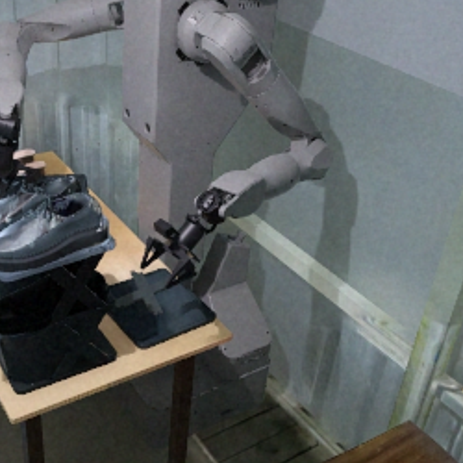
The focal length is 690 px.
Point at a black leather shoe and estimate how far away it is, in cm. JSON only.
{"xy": [26, 250], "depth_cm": 142.4}
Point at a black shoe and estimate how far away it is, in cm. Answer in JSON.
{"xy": [34, 304], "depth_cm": 151.6}
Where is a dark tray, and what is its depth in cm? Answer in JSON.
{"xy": [173, 325], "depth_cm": 182.5}
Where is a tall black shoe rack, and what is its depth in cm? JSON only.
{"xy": [21, 352], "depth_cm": 170.4}
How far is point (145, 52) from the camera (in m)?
1.805
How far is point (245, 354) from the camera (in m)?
2.369
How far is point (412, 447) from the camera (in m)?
1.760
